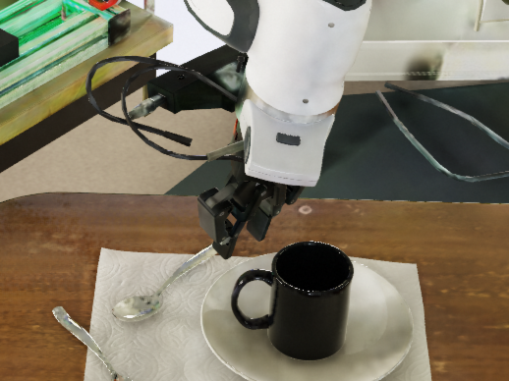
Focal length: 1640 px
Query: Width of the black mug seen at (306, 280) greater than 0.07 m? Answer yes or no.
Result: yes
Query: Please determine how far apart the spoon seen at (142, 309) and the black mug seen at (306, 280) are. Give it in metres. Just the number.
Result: 0.18
